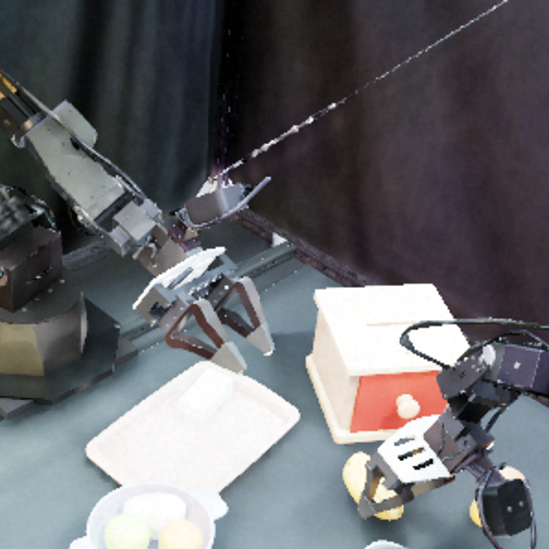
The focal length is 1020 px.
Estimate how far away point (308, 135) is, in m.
1.378
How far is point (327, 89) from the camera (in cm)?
132.3
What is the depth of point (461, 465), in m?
0.957
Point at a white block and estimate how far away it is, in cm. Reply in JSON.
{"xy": [210, 387], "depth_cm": 117.8}
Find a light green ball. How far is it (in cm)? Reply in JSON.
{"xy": [120, 531], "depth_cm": 96.9}
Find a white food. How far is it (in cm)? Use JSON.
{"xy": [159, 513], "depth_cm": 98.6}
